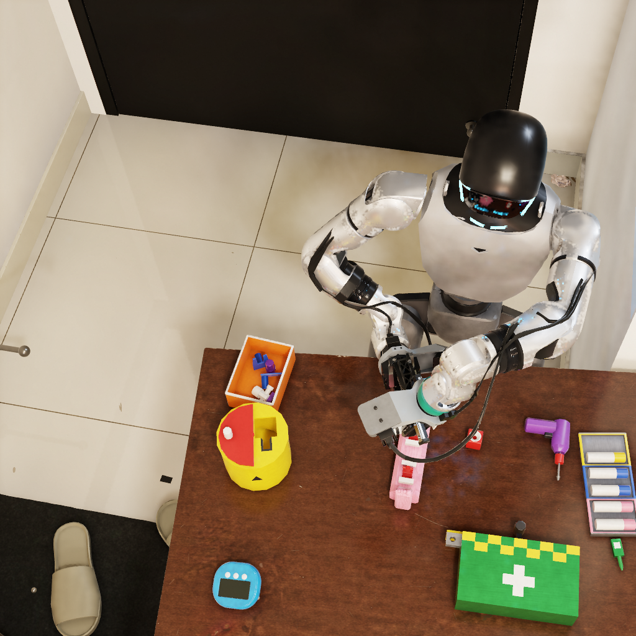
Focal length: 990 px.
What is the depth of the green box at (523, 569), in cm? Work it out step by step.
Actual span ≈ 18.2 cm
Edge pixels: (458, 560), (578, 577)
Span in pixels = √((578 - 458)² + (577 - 560)²) = 121 px
Distance from the camera = focal length × actual span / span in pixels = 990 × 18.2 / 121 = 148.9 cm
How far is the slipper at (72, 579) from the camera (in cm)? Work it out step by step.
Actual span ≈ 10.1 cm
Edge pixels: (52, 579), (96, 579)
Span in pixels = 96 - 52 = 44 px
Distance from the camera = focal length × actual span / span in pixels = 990 × 10.1 / 44 = 227.2 cm
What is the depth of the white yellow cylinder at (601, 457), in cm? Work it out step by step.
Actual span ≈ 6.4 cm
Edge pixels: (586, 457), (625, 457)
Span in pixels = 625 - 586 = 39 px
Distance from the camera = focal length × actual span / span in pixels = 990 × 6.4 / 39 = 162.5 cm
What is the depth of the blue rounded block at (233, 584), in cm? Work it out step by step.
Actual span ≈ 7.7 cm
Edge pixels: (213, 583), (260, 587)
Span in pixels = √((260 - 213)² + (587 - 583)²) = 47 px
Distance from the camera = focal length × actual span / span in pixels = 990 × 7.7 / 47 = 162.2 cm
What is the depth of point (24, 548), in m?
2.388
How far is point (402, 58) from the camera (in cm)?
265.8
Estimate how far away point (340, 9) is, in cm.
255.8
